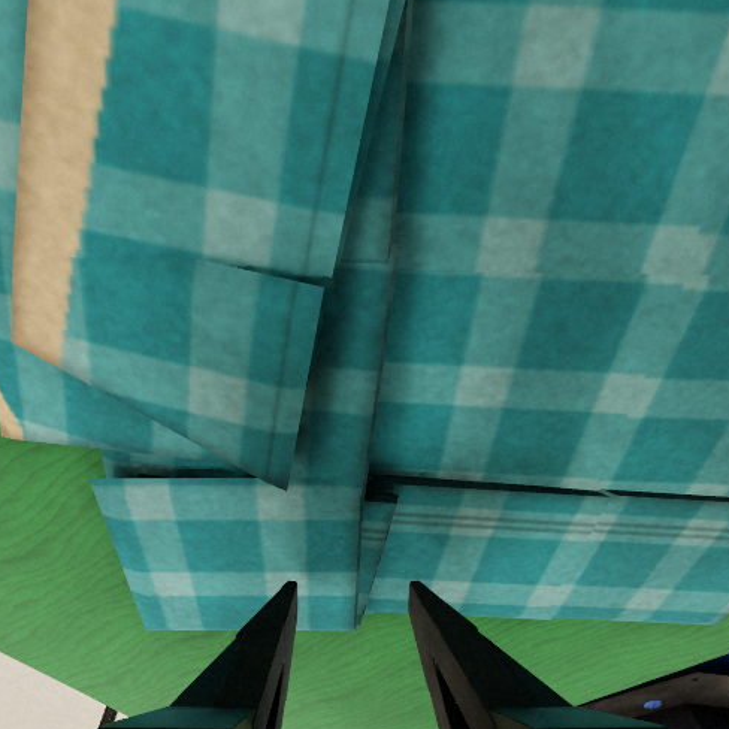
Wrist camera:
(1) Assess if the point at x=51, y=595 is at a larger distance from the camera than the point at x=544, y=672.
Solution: Nope.
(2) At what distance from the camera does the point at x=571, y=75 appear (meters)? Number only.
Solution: 0.101
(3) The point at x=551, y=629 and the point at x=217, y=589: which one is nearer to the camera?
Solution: point at x=217, y=589
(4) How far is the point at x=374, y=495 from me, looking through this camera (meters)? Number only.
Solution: 0.148
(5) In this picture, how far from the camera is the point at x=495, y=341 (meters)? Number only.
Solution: 0.129
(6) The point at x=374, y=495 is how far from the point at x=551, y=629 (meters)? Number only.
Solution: 0.130
